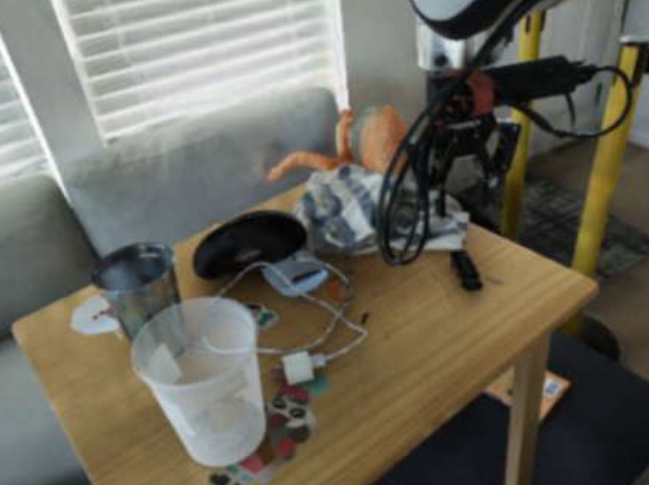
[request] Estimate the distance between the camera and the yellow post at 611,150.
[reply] 145.7 centimeters
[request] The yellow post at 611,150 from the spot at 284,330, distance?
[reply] 112.7 centimeters
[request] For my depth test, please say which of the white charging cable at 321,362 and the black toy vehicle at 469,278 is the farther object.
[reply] The black toy vehicle
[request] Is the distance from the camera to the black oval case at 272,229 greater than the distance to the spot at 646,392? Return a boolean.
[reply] False
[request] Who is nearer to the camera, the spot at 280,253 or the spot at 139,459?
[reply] The spot at 139,459
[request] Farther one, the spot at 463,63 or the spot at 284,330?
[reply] The spot at 284,330
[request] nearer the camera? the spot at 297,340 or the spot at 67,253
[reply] The spot at 297,340
